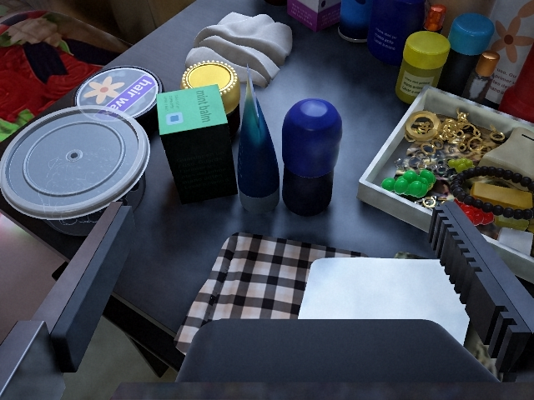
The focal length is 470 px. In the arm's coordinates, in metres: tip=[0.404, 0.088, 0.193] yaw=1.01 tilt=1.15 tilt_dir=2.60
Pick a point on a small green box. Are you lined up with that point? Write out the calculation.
Small green box: pixel (189, 152)
Going straight down, the gripper lands at: (283, 383)
Gap right in the image ≈ -0.068 m
Gap up in the image ≈ 0.157 m
Image right, in the arm's axes = (cos(yaw), sin(yaw)) = (cos(1.01), sin(1.01)) = (0.532, 0.847)
Image up, in the arm's axes = (-sin(yaw), cos(yaw)) = (-0.847, 0.532)
Move = gap right · image right + gap up · image up = -0.068 · (0.532, 0.847) + 0.157 · (-0.847, 0.532) = (-0.169, 0.026) m
Target = tip + move = (0.404, 0.088) + (-0.169, 0.026) = (0.235, 0.114) m
Length of the move = √((-0.169)² + 0.026²) = 0.171 m
Lined up (within 0.02 m)? 0.171 ≥ 0.02, so no
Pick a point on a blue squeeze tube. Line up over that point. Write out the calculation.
Blue squeeze tube: pixel (252, 154)
Going straight down, the gripper lands at: (283, 383)
Gap right in the image ≈ -0.019 m
Gap up in the image ≈ 0.138 m
Image right, in the arm's axes = (cos(yaw), sin(yaw)) = (cos(1.01), sin(1.01)) = (0.532, 0.847)
Image up, in the arm's axes = (-sin(yaw), cos(yaw)) = (-0.847, 0.532)
Move = gap right · image right + gap up · image up = -0.019 · (0.532, 0.847) + 0.138 · (-0.847, 0.532) = (-0.127, 0.057) m
Target = tip + move = (0.404, 0.088) + (-0.127, 0.057) = (0.277, 0.145) m
Length of the move = √((-0.127)² + 0.057²) = 0.139 m
Already lined up (within 0.02 m)? 0.139 ≥ 0.02, so no
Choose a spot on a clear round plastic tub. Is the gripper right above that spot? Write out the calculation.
Clear round plastic tub: pixel (43, 166)
Going straight down, the gripper lands at: (283, 383)
Gap right in the image ≈ -0.184 m
Gap up in the image ≈ 0.155 m
Image right, in the arm's axes = (cos(yaw), sin(yaw)) = (cos(1.01), sin(1.01)) = (0.532, 0.847)
Image up, in the arm's axes = (-sin(yaw), cos(yaw)) = (-0.847, 0.532)
Move = gap right · image right + gap up · image up = -0.184 · (0.532, 0.847) + 0.155 · (-0.847, 0.532) = (-0.229, -0.073) m
Target = tip + move = (0.404, 0.088) + (-0.229, -0.073) = (0.175, 0.015) m
Length of the move = √((-0.229)² + (-0.073)²) = 0.240 m
Lined up (within 0.02 m)? 0.240 ≥ 0.02, so no
